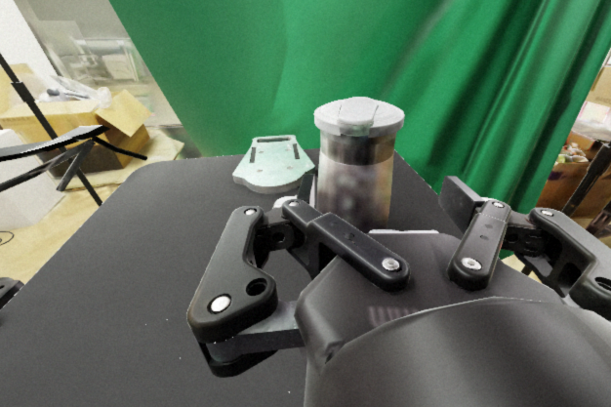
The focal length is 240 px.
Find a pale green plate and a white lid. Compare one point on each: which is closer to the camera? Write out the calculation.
Pale green plate: pixel (286, 160), depth ≈ 59.2 cm
White lid: pixel (353, 113), depth ≈ 20.5 cm
Comparison: 20.5 < 59.2
Answer: white lid
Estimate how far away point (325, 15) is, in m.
0.57
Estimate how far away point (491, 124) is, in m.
0.58
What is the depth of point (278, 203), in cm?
12.5
